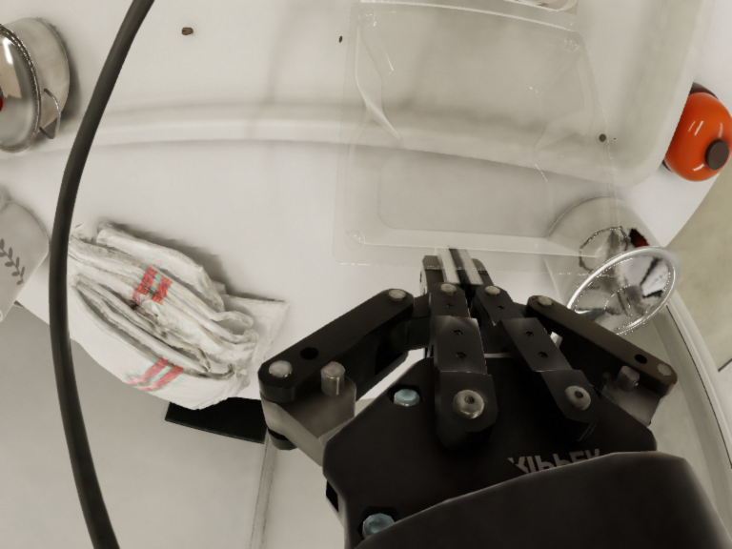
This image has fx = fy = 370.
Question: Which has the larger distance to the camera, the small steel pot at x=39, y=34 or the towel at x=164, y=368?
Answer: Farther: the towel

Question: Which one is deeper in the image, the spot at x=6, y=175 or the spot at x=686, y=235?
Answer: The spot at x=686, y=235, by depth.

Question: Which is nearer to us in this shot, the spot at x=701, y=350 or the spot at x=391, y=455?
Answer: The spot at x=391, y=455, it seems.

Question: Distance of the spot at x=275, y=128 from the lens (centimeters)?
Answer: Its depth is about 18.7 cm.

